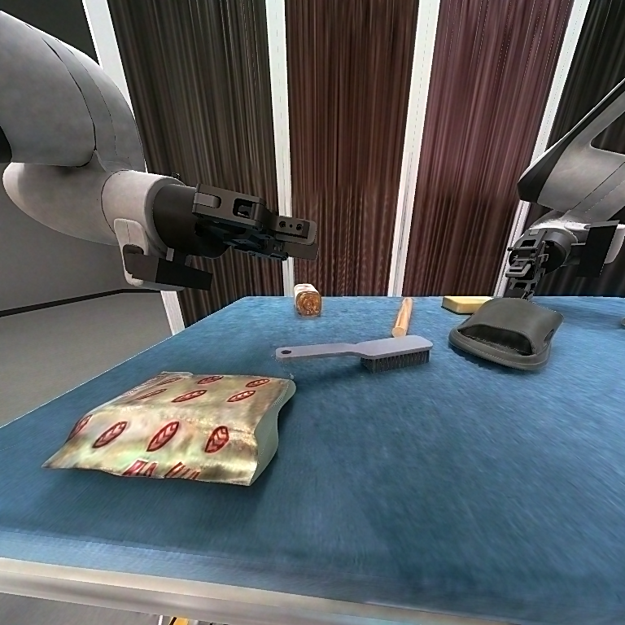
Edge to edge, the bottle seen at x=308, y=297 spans 6.3 centimeters.
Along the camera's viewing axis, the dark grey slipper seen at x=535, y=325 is 26.0 centimeters out.
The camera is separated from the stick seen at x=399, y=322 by 34.6 centimeters.
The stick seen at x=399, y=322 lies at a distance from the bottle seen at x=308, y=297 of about 20.1 centimeters.
